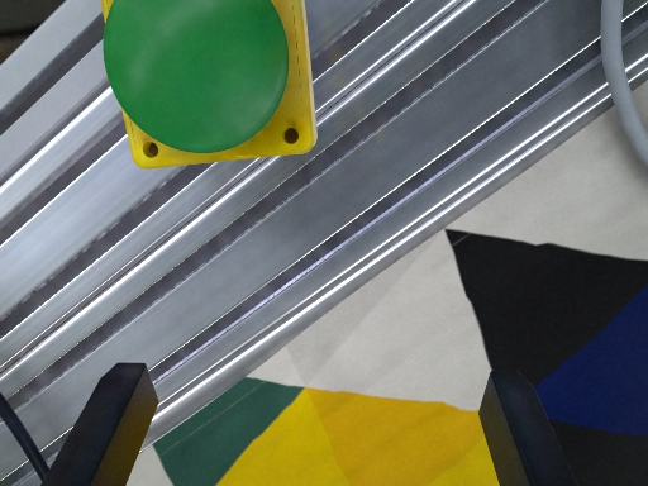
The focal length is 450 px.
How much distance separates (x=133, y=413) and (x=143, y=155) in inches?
4.10

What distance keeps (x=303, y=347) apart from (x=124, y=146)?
0.150 meters

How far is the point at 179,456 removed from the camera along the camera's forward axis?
29.0cm

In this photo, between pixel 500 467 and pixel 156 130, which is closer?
pixel 500 467

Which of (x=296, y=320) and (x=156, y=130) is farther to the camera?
(x=296, y=320)

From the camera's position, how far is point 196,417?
282 millimetres

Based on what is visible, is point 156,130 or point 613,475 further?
point 613,475

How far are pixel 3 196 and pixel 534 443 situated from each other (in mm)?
278

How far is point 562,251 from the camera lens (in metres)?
0.249

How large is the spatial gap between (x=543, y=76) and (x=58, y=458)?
0.813ft

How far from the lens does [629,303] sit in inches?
9.92

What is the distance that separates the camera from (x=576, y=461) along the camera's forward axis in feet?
0.924

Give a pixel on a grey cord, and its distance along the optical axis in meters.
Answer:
(615, 77), 0.209 meters

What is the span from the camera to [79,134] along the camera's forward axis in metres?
0.239

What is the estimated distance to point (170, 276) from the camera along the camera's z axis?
10.61 inches

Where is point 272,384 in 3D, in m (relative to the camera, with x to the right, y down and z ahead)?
(-0.031, 0.085, 0.273)

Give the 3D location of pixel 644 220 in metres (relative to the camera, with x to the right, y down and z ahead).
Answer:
(0.173, -0.012, 0.243)

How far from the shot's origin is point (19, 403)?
0.295 meters
